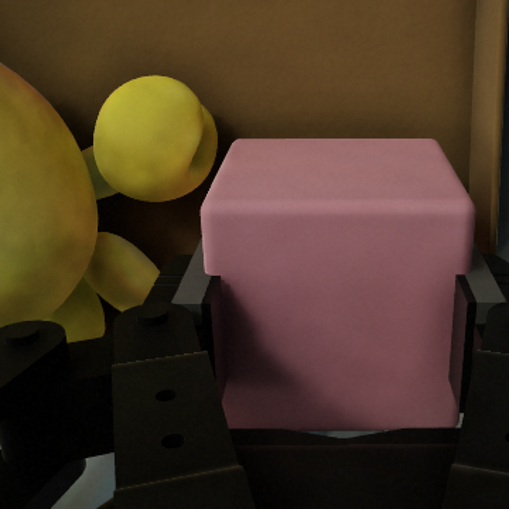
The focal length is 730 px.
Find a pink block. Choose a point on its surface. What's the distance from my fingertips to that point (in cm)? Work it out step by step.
Where the fingertips would meet: pixel (337, 283), depth ≈ 15.5 cm
Pink block: pixel (283, 238), depth ≈ 12.9 cm
Forward = object depth − fingertip depth = 12.9 − 15.5 = -2.6 cm
Right of the fingertips ≈ -0.9 cm
Down from the fingertips ≈ -0.9 cm
Distance = √(forward² + right² + down²) = √((-2.6)² + (-0.9)² + (-0.9)²) = 2.9 cm
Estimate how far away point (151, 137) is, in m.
0.155
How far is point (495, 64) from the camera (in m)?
0.157
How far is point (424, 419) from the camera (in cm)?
14.4
